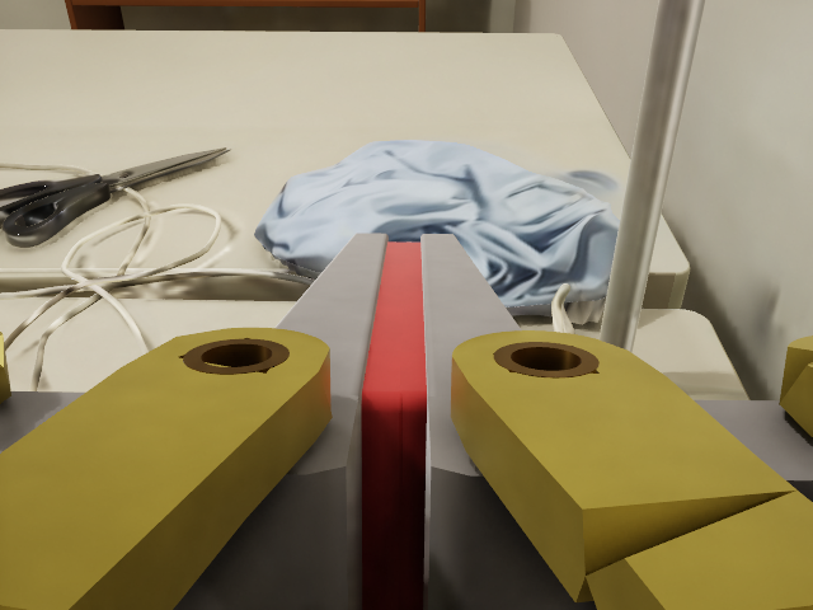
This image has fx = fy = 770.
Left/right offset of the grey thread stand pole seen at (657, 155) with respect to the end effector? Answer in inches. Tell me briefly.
4.1 in right.
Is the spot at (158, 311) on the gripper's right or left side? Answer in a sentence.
I'm going with left.
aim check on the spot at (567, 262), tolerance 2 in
nope
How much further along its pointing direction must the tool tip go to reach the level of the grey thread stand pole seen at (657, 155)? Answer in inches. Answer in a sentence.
I'd say 9.1 in.
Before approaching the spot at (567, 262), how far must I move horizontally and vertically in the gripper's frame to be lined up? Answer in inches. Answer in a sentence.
Go 3.5 in right and 2.6 in down.
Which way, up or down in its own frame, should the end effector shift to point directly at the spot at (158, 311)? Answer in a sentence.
You'd move down.
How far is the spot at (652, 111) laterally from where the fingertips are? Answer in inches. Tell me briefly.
Around 3.9 in right.
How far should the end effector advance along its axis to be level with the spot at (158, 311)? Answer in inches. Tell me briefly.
13.2 in from the fingertips.
